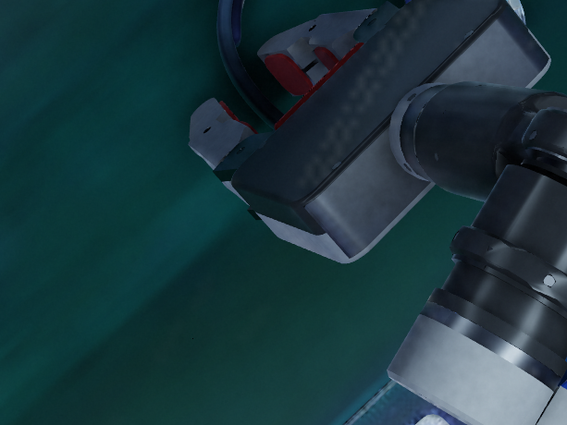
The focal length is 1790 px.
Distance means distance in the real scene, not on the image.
the point at (349,141) / the point at (127,417) distance: 29.5 centimetres
the point at (458,170) depth from viewpoint: 75.7 centimetres
less depth (the point at (349,141) vs the point at (127,417)): The point at (349,141)
